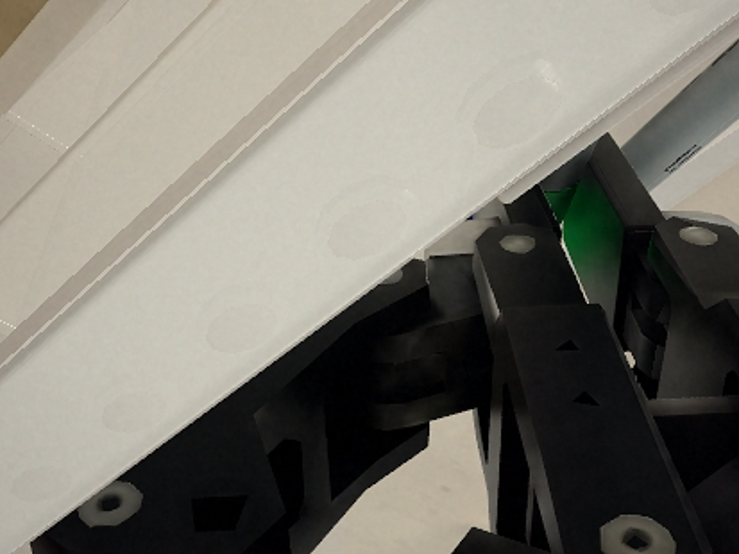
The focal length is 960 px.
- Pick the farther one: point <571, 474> or point <738, 313>.
= point <738, 313>
- Tell me the distance between the camera and point <605, 258>. Use cm.
= 14.6
- How far does point <151, 522> lie from the point of view of this shot in cm?
= 8.5
- Is the separation between point <695, 529> and the camera under 4 cm? Yes or no?
= No
